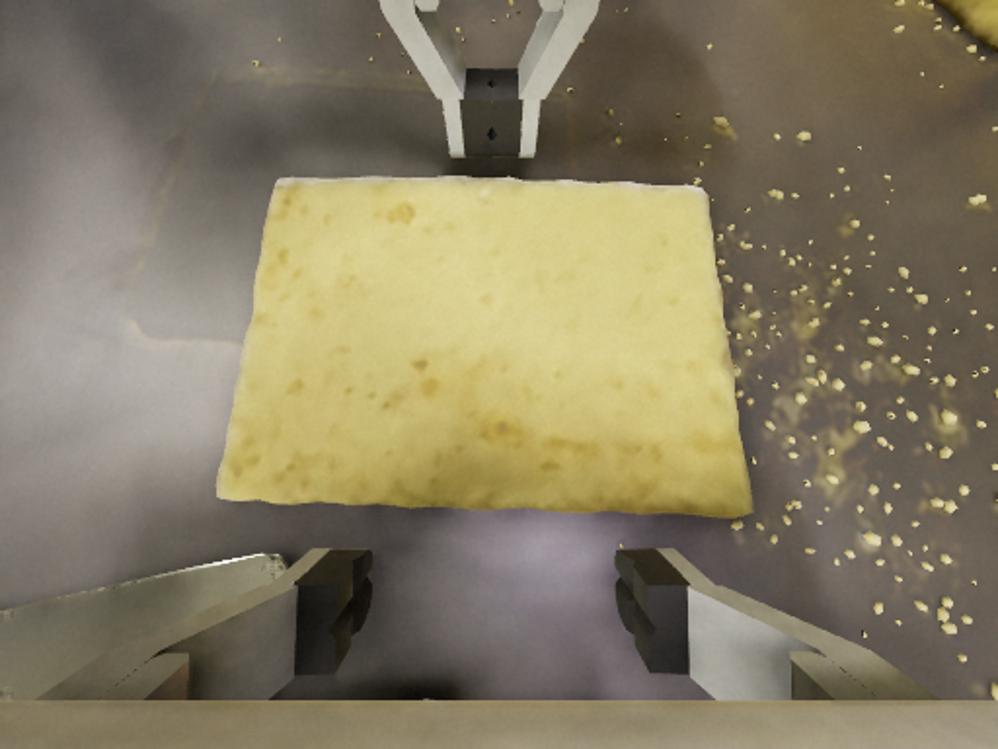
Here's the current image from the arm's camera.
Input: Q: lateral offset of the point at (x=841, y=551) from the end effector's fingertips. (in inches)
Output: right 4.1
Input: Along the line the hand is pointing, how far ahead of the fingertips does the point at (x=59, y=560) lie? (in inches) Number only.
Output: 0.4
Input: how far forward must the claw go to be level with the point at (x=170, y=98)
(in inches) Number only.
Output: 1.4
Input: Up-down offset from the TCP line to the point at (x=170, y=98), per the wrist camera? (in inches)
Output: up 6.8
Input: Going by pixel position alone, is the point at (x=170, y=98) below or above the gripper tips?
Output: above
